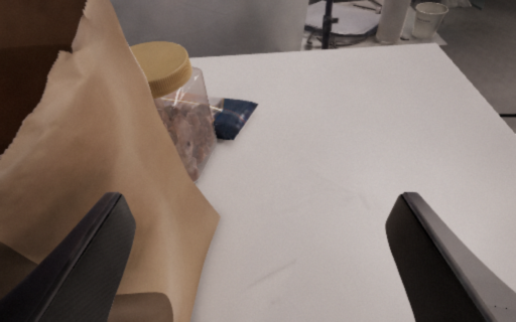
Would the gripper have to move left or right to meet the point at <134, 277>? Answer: left
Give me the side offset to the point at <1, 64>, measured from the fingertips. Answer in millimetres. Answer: left 208 millimetres
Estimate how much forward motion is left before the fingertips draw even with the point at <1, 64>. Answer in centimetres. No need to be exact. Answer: about 16 centimetres
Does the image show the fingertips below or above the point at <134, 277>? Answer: above
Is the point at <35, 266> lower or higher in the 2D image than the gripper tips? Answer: lower
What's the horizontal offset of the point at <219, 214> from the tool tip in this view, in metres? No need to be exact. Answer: left 0.05 metres
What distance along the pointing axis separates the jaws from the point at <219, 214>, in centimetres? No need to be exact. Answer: about 15 centimetres
